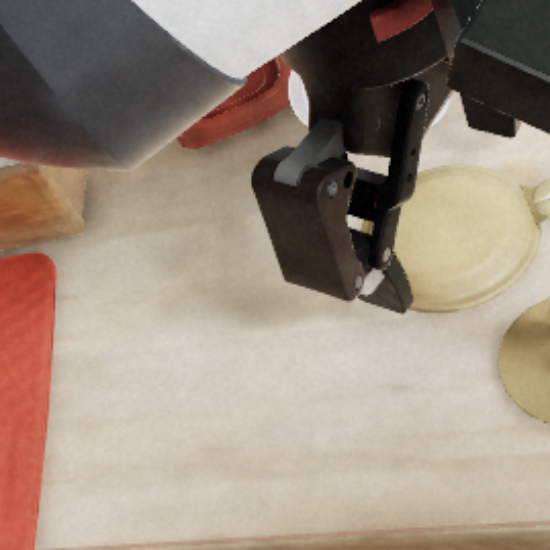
Farther one, point [13, 170] or point [41, 138]? Answer in JSON.
Answer: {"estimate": "point [13, 170]"}
how far away is point [50, 21] from the camera in this shot
(Unit: cm) Round it. Answer in JSON.
Answer: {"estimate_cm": 17}
Let me know the depth of point [499, 230]. (Unit: cm) Round it. Answer in JSON.
Answer: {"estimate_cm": 48}
Taking depth into account, what's the distance between point [13, 170] and point [41, 138]? (Unit: cm) Round it. Answer in JSON.
Answer: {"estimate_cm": 35}
